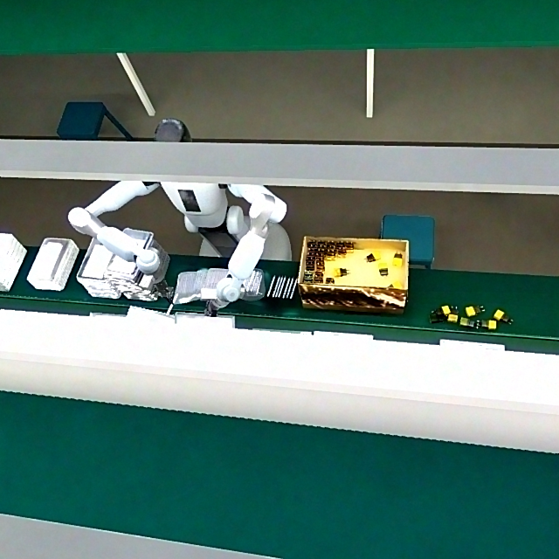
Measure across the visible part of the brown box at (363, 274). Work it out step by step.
Actual size ≈ 48.0 cm
Endpoints: (298, 272), (407, 277)
Size in pixels = sqrt((407 - 298)^2 + (277 - 272)^2) = 109 px
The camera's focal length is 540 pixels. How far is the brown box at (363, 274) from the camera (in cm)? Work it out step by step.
Distance = focal length * actual size / size in pixels = 540 * 48.0 / 109 = 237.8 cm
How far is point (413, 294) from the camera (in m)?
2.47
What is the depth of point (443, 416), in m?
1.73
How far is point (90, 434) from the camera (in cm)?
240.4
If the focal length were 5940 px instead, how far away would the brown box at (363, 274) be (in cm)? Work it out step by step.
Distance = focal length * actual size / size in pixels = 5940 * 48.0 / 109 = 2615.8 cm
